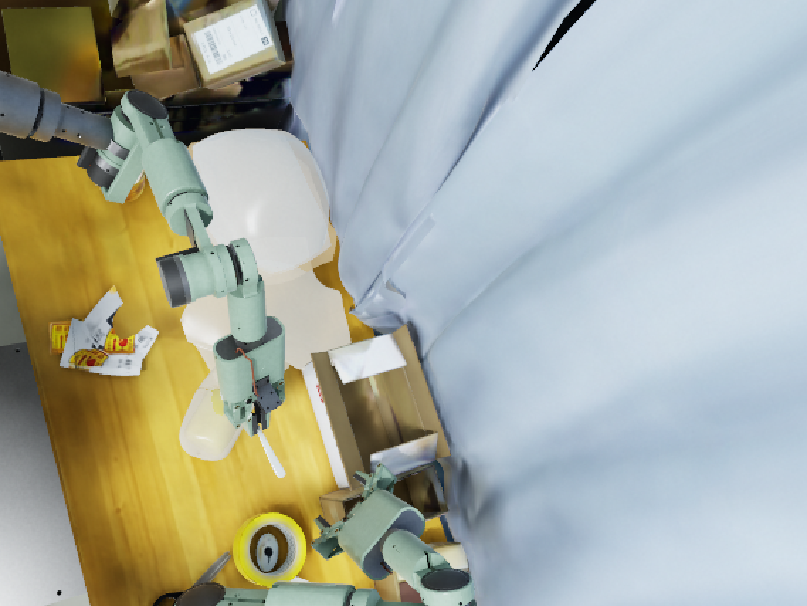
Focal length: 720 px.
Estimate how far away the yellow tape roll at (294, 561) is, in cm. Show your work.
Physical size ≈ 11.9 cm
Edges: (232, 549), (306, 549)
Apparent size = 306 - 232 = 74 px
Depth = focal length · physical size / apparent size = 720 · 11.9 / 74 = 115.8 cm
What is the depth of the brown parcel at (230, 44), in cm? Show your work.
Physical size ≈ 16.3 cm
Edges: (193, 58), (276, 27)
Apparent size = √((276 - 193)² + (58 - 27)²) = 89 px
Depth = focal length · physical size / apparent size = 720 · 16.3 / 89 = 131.9 cm
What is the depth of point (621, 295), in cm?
69.3
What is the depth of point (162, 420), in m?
1.212
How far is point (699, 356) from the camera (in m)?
0.634
